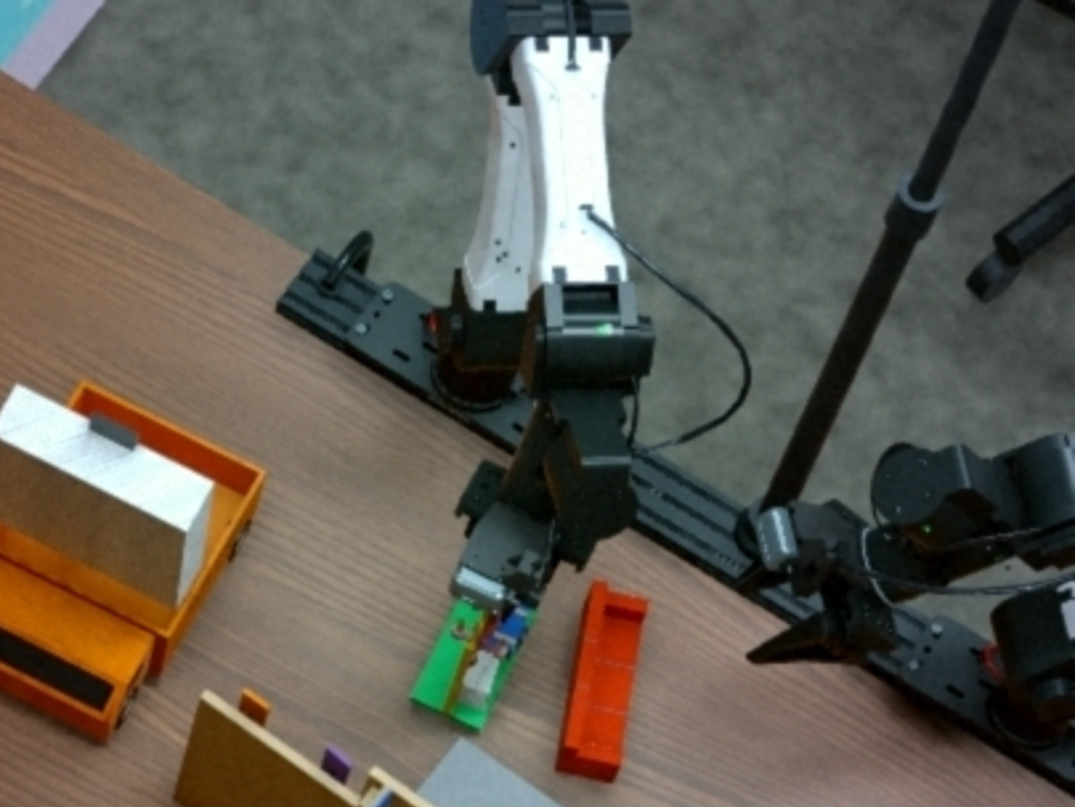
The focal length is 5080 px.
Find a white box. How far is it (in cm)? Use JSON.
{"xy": [128, 479], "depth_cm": 355.2}
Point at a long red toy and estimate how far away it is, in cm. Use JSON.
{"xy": [603, 688], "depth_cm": 383.3}
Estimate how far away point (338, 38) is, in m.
5.017
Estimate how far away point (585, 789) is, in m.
3.813
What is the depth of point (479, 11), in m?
3.676
